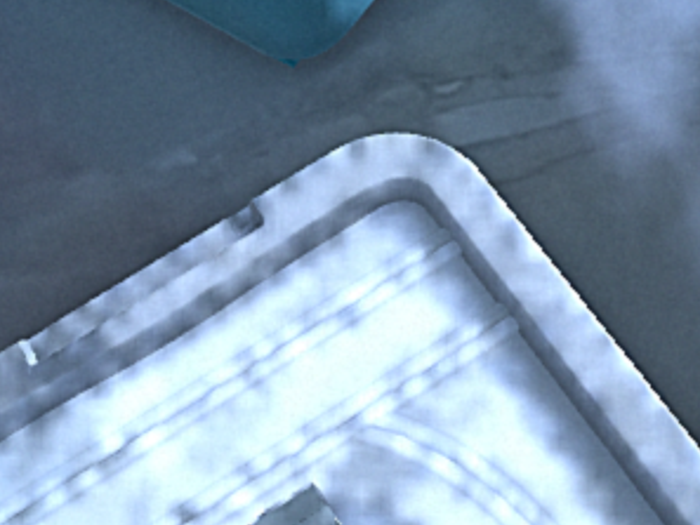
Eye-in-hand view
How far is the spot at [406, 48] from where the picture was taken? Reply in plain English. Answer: The estimated depth of the spot at [406, 48] from the camera is 403 mm.
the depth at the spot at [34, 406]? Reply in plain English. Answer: The camera sees the spot at [34, 406] at a depth of 348 mm.
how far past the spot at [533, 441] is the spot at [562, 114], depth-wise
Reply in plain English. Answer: The spot at [562, 114] is more remote from the camera than the spot at [533, 441] by 56 mm.
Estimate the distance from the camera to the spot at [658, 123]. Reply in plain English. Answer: The picture puts the spot at [658, 123] at a depth of 377 mm.
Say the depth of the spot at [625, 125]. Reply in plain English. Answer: The range from the camera to the spot at [625, 125] is 378 mm.
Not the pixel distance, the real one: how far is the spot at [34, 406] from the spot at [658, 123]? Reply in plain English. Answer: Measured in 3D, the distance from the spot at [34, 406] to the spot at [658, 123] is 232 mm.
